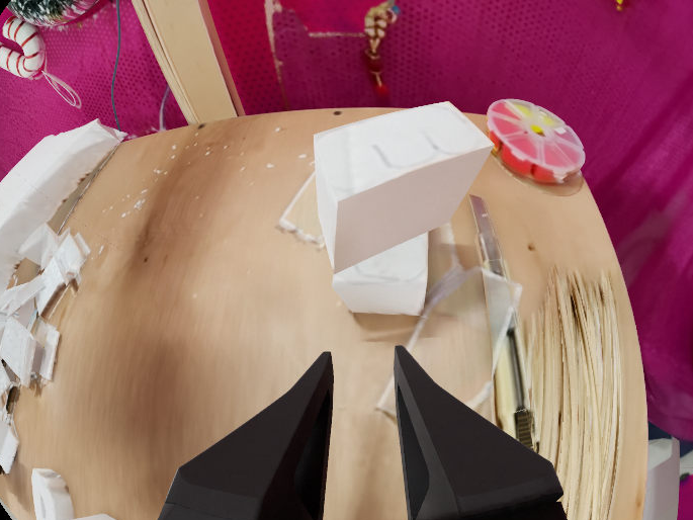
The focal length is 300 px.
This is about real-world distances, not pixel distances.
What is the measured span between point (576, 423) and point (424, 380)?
149 millimetres

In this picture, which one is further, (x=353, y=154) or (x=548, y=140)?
(x=548, y=140)

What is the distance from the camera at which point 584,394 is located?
0.466 ft

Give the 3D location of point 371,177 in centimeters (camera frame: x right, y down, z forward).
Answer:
(0.9, -3.0, 10.6)

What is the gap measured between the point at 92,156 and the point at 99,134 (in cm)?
3.3

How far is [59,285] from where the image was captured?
8.04 inches

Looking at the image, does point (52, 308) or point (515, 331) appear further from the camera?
point (52, 308)

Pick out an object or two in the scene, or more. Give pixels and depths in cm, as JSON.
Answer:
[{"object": "styrofoam offcut", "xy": [38, 285], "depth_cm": 19.8}, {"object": "bamboo skewer", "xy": [535, 384], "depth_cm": 15.1}, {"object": "round compartment box", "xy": [552, 152], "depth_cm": 21.2}, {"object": "large white styrofoam slab", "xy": [56, 161], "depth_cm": 22.4}]

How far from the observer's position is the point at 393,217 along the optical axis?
0.413ft

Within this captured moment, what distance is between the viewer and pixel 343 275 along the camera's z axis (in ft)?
0.474

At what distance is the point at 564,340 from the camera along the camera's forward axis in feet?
0.518

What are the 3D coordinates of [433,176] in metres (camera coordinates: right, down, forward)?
(0.035, -0.033, 0.113)

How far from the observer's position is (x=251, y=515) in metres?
0.034

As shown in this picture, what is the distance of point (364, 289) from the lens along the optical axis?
5.76 inches

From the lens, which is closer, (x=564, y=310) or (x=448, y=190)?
(x=448, y=190)

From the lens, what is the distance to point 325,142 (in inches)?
4.61

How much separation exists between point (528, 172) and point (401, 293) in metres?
0.177

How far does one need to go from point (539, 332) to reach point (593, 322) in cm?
5.2
